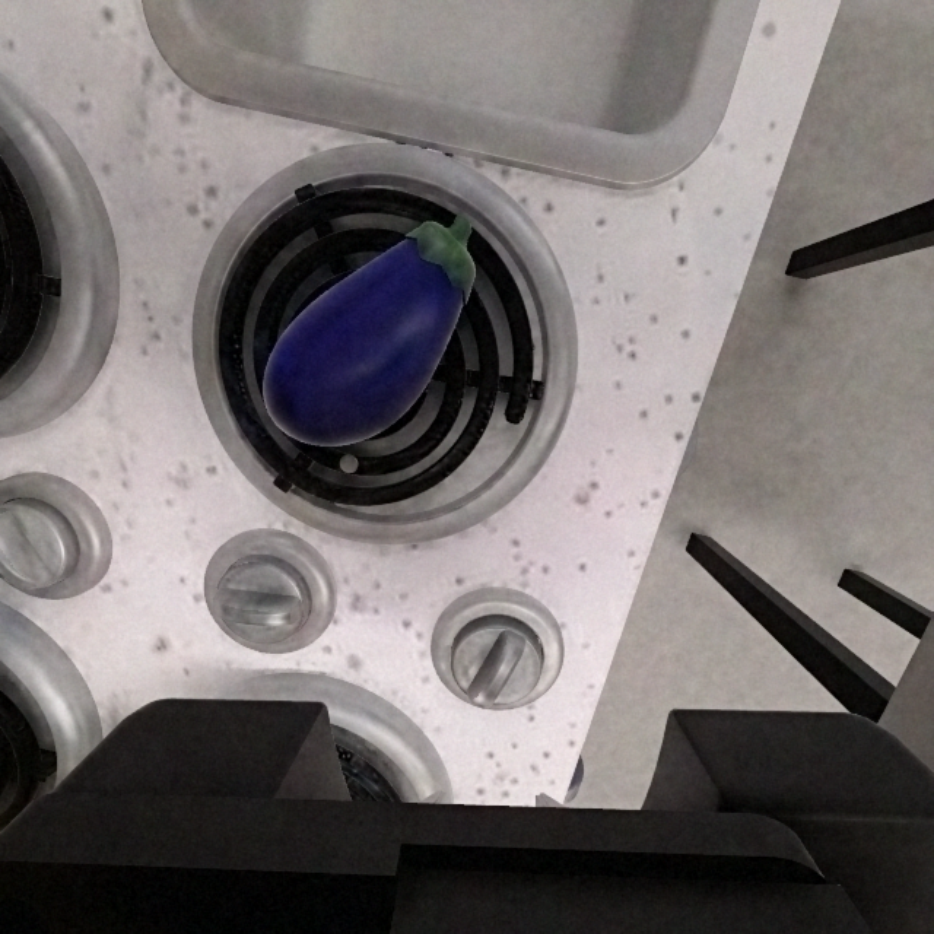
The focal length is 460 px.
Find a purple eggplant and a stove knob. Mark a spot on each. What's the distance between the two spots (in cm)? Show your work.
Purple eggplant: at (362, 326), depth ≈ 11.3 cm
Stove knob: at (267, 613), depth ≈ 17.0 cm
Difference in the image plane ≈ 10.0 cm
Depth difference = 17.0 - 11.3 = 5.7 cm
Straight-line distance = √(difference in the image plane² + depth difference²) = √(10.0² + 5.7²) = 11.5 cm
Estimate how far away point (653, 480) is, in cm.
17.2
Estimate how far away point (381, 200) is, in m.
0.139
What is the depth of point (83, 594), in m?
0.196
